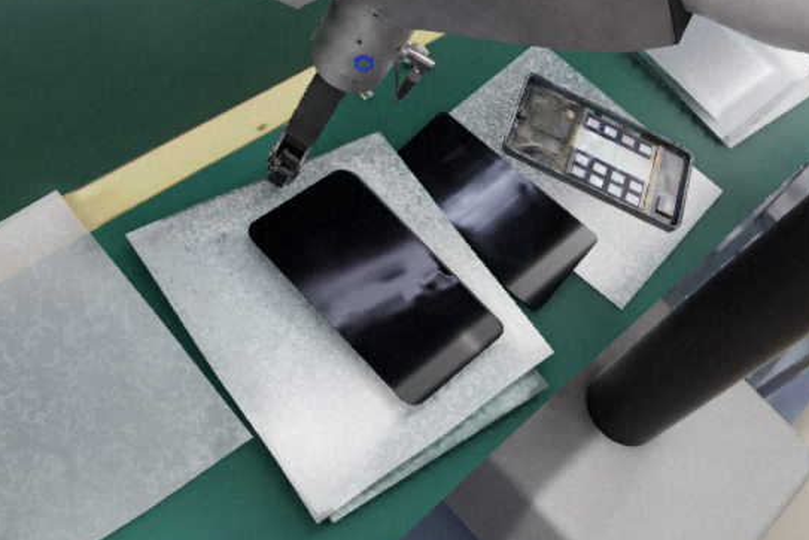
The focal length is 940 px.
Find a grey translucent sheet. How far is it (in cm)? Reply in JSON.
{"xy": [32, 346], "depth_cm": 69.9}
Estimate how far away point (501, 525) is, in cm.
144.4
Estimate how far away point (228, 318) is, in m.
0.727
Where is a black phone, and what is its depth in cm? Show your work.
Pixel: (337, 249)
Endpoints: (296, 195), (460, 370)
Apparent size = √((460 - 296)² + (370 - 195)²) = 240 px
Physical size ≈ 19.7 cm
Depth = focal length · physical size / apparent size = 940 · 19.7 / 240 = 77.2 cm
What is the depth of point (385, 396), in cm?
72.9
